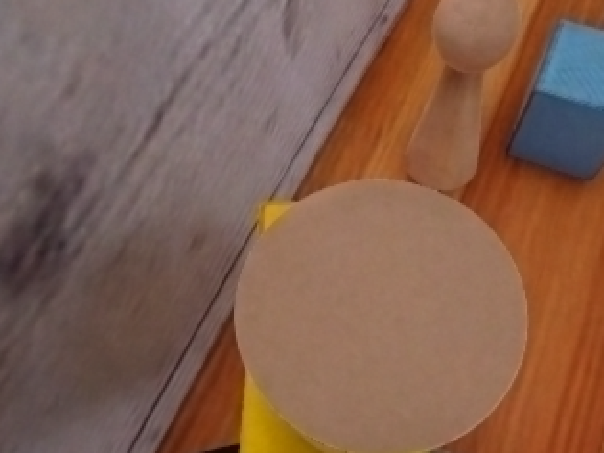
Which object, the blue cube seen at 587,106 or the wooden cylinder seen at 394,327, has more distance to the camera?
blue cube
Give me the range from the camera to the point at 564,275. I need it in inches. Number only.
5.3
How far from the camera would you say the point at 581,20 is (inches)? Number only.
7.3
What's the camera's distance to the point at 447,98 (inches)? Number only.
5.1
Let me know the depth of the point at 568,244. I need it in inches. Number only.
5.5
